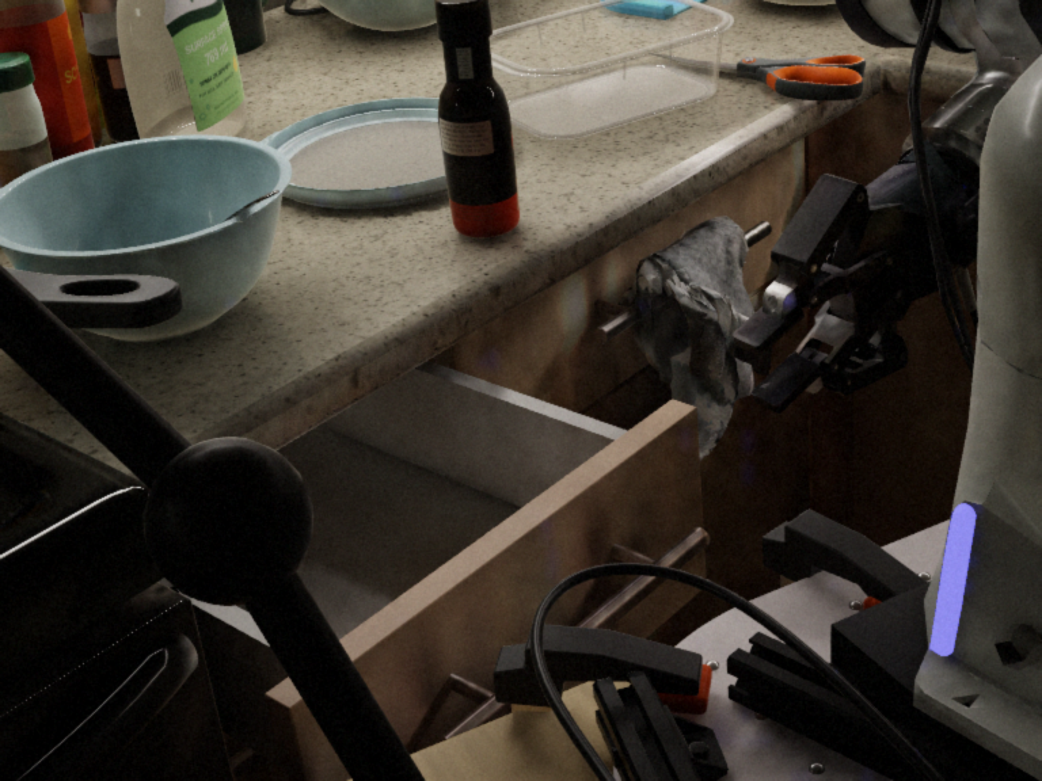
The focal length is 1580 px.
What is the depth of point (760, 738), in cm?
67.2
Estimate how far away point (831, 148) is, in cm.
132.9
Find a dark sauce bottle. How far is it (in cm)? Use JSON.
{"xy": [468, 137], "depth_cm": 99.8}
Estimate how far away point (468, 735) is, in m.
0.704
